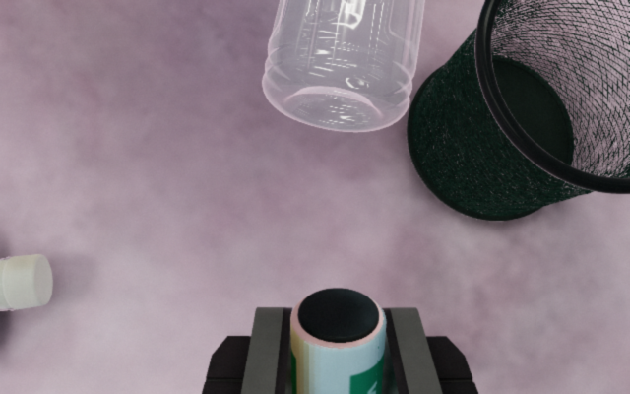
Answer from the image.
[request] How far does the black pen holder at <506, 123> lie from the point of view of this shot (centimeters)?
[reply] Around 17.3 cm.
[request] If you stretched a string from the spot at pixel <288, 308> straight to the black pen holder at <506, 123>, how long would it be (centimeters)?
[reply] Around 10.6 cm.
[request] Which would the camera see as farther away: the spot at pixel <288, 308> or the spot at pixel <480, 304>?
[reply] The spot at pixel <480, 304>.
